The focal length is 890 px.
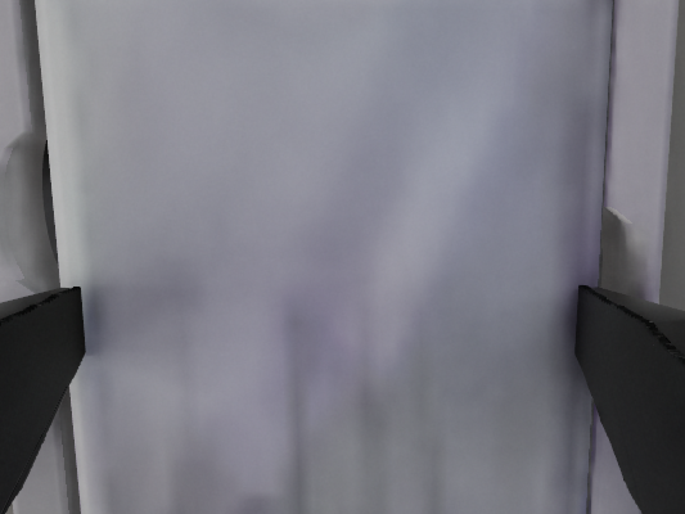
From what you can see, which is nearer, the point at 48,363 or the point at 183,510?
the point at 48,363

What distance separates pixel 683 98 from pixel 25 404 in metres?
0.126

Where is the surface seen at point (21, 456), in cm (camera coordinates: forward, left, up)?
(10.3, 3.7, -2.3)

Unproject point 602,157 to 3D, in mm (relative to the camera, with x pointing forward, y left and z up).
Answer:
(122, -35, 14)

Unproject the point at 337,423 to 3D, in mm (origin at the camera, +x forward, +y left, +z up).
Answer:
(131, 1, -24)

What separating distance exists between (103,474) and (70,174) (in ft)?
0.147

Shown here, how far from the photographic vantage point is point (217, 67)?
119 mm

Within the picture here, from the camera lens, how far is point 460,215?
12.3 centimetres

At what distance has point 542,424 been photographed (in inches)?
5.13

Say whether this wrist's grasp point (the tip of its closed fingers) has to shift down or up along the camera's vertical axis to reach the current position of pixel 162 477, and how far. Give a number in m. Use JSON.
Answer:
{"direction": "down", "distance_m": 0.027}

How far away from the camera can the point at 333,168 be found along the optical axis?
122 millimetres

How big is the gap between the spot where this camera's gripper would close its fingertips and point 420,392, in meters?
0.020

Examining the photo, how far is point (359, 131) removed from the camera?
0.397 ft

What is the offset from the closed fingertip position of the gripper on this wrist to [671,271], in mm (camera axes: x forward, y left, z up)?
(37, -65, 3)

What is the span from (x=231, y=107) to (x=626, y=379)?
6.1 cm

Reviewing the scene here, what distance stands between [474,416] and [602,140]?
43 mm

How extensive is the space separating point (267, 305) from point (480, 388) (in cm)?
3.3

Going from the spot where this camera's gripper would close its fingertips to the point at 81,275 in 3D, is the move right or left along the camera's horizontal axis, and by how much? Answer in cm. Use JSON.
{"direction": "left", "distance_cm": 3.5}

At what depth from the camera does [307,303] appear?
0.127m

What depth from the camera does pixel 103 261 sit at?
0.125 m

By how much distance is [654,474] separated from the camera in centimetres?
9.3

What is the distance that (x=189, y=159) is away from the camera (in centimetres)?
12.2
